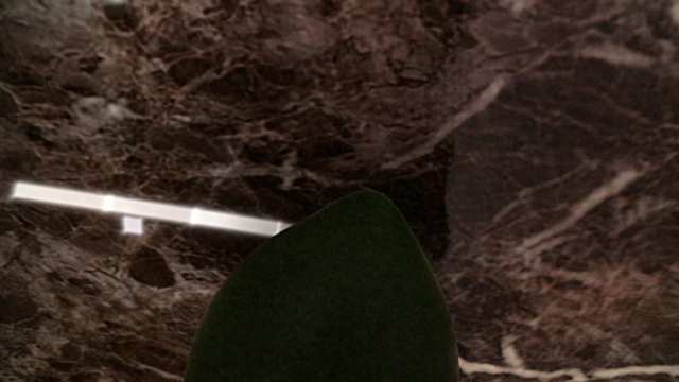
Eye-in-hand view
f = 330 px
The depth of pixel (301, 358) is 0.061 m.
Of pixel (146, 318) and pixel (154, 73), the one in front from the camera's view is pixel (154, 73).
The camera is separated from pixel (308, 275) by 0.068 m.
